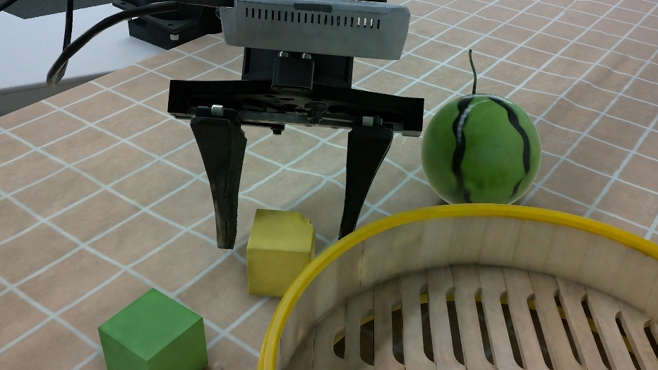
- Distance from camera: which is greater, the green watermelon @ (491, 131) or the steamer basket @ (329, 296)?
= green watermelon
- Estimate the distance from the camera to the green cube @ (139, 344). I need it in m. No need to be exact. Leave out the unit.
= 0.31
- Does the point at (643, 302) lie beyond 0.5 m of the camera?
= no
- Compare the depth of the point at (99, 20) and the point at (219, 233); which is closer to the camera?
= point at (219, 233)
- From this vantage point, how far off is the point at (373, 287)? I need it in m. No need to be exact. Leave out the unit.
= 0.36
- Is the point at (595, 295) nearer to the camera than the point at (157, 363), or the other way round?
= point at (157, 363)
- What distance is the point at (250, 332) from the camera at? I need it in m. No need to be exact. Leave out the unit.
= 0.36
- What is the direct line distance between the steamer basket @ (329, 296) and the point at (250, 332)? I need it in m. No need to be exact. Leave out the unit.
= 0.06
